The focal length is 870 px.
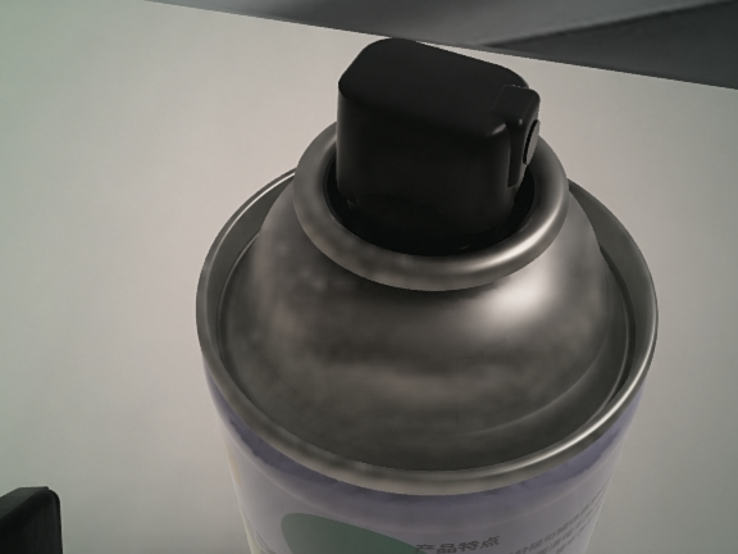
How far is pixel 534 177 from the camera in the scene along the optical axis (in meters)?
0.10

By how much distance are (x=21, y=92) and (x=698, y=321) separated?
28.6cm

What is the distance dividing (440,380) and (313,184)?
2.6 centimetres

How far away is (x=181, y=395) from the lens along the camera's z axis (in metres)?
0.26

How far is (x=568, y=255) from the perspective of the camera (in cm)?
9.9

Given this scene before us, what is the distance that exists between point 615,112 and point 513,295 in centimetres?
28.5

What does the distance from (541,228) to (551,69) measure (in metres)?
0.30

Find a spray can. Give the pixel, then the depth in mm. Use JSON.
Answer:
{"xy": [420, 341], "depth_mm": 92}

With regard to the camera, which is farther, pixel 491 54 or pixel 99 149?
pixel 491 54

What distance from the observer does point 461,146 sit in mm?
86

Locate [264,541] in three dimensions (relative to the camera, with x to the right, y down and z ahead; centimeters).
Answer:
(-1.5, 3.7, 12.3)

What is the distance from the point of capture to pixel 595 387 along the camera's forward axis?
0.336 ft

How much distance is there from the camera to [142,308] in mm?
287

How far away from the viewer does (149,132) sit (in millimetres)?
351

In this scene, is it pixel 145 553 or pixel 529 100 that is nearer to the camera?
pixel 529 100

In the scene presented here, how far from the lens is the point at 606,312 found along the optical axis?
4.20 inches

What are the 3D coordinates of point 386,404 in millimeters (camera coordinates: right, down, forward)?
(2, 14, 95)

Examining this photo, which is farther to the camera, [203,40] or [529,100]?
[203,40]
